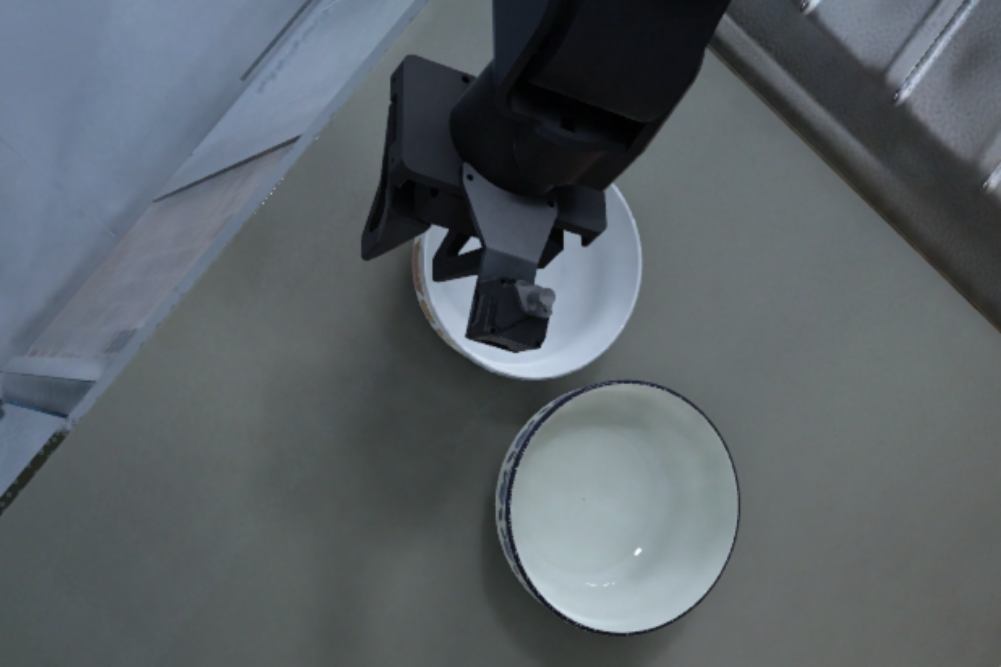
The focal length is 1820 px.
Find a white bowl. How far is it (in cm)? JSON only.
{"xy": [640, 552], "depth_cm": 116.1}
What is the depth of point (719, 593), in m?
1.188
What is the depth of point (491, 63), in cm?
76.8
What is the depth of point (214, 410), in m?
1.090
